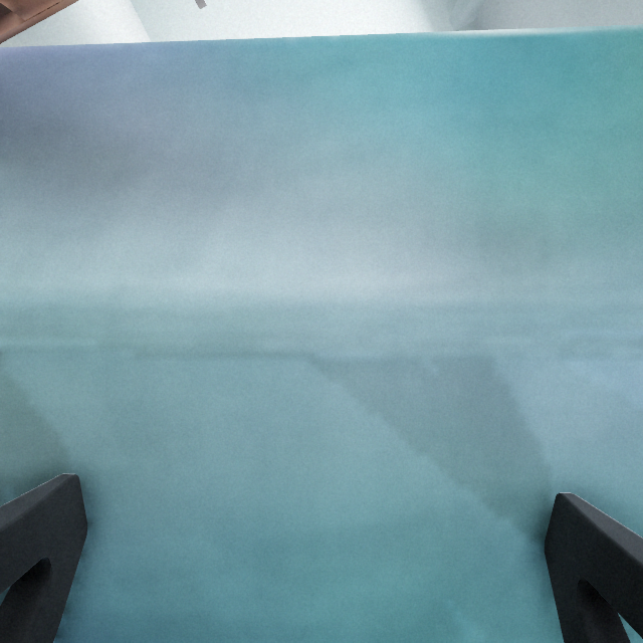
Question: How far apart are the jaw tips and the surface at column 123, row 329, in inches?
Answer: The surface at column 123, row 329 is 1.9 inches away.

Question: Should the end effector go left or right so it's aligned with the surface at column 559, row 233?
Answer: Right!

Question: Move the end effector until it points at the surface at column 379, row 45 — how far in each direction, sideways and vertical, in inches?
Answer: Just 0.5 inches to the right and 3.0 inches up.

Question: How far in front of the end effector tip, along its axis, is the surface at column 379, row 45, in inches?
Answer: Around 3.0 inches forward.

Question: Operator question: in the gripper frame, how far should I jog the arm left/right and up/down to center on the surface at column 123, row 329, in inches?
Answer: To center the surface at column 123, row 329 on the tool axis, the gripper moves 1.4 inches to the left and 1.3 inches up.

